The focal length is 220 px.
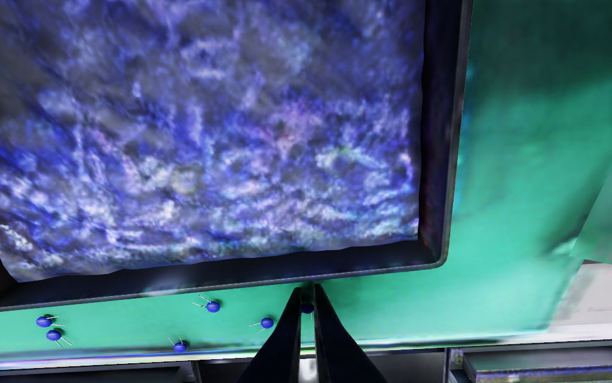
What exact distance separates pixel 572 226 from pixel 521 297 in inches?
1.70

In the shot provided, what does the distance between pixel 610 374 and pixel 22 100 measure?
11.06 inches

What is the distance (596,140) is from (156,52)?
0.502 ft

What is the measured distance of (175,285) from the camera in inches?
3.42

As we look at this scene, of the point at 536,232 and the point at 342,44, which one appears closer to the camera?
the point at 342,44

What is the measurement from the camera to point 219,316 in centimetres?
12.0

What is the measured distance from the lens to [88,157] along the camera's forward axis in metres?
0.075

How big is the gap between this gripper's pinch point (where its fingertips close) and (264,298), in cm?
2.3

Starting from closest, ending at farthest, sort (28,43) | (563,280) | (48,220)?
1. (28,43)
2. (48,220)
3. (563,280)

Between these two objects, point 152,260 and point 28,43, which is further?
point 152,260

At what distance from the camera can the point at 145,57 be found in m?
0.064

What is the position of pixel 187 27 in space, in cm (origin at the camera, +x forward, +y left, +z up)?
(6.1, 3.3, 4.5)

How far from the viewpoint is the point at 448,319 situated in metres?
0.121

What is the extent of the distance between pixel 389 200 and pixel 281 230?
4.3cm

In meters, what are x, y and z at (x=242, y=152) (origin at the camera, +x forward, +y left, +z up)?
(0.074, 0.021, 0.013)

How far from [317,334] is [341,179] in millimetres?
68

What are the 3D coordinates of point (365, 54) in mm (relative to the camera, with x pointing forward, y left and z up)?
(63, -17, 39)

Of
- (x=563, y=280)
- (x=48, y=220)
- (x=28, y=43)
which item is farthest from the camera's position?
(x=563, y=280)

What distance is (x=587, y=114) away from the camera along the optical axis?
0.259 feet

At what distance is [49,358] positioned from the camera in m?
0.132

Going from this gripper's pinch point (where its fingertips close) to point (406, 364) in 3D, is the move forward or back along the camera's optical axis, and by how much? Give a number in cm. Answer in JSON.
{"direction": "forward", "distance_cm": 15.2}

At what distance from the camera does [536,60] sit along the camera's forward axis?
7.2cm

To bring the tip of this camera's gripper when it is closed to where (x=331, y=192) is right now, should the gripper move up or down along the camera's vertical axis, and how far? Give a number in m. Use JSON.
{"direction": "up", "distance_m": 0.051}

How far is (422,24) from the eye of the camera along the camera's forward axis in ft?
0.199

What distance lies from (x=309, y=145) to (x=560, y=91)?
88mm

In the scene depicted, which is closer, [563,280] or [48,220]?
[48,220]

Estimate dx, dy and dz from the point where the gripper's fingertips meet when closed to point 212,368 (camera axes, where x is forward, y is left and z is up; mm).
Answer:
(157, 114, -161)
